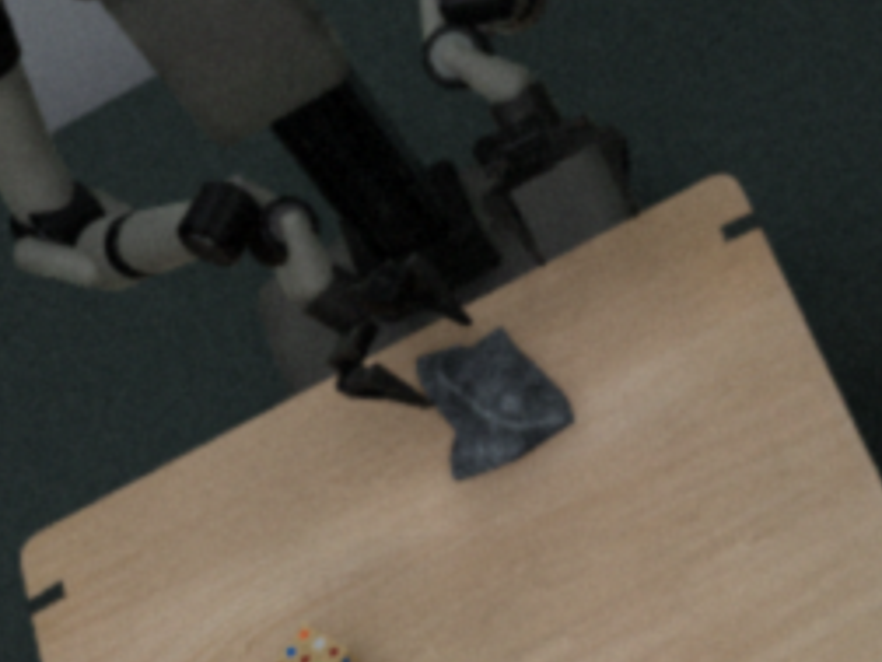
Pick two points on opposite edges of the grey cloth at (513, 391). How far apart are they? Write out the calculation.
Actual span ≈ 10.9 cm
Opposite edges: (445, 417), (551, 378)
Apparent span = √((551 − 445)² + (417 − 378)²) = 113 px
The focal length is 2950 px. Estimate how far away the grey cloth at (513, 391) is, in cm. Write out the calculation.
Depth = focal length × actual span / apparent span = 2950 × 10.9 / 113 = 284.6 cm
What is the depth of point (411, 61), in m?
4.088
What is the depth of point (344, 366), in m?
2.746
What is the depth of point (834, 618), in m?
2.506
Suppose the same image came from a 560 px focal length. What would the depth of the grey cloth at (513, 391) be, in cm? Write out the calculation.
Depth = focal length × actual span / apparent span = 560 × 10.9 / 113 = 54.0 cm
